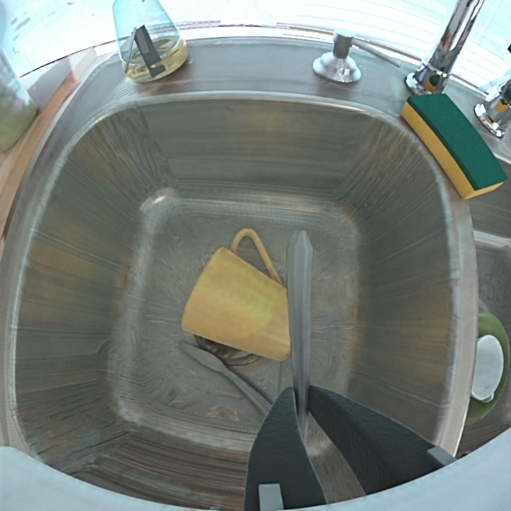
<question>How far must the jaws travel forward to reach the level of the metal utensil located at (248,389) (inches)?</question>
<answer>7.1 inches</answer>
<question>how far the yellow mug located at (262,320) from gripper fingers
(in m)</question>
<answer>0.119 meters</answer>
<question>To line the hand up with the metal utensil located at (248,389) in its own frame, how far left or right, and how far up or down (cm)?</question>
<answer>Left 2.9 centimeters; down 7.4 centimeters</answer>
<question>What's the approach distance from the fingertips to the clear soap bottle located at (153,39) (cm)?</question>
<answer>0.6 centimeters</answer>
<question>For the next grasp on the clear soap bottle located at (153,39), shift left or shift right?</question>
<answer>Left</answer>
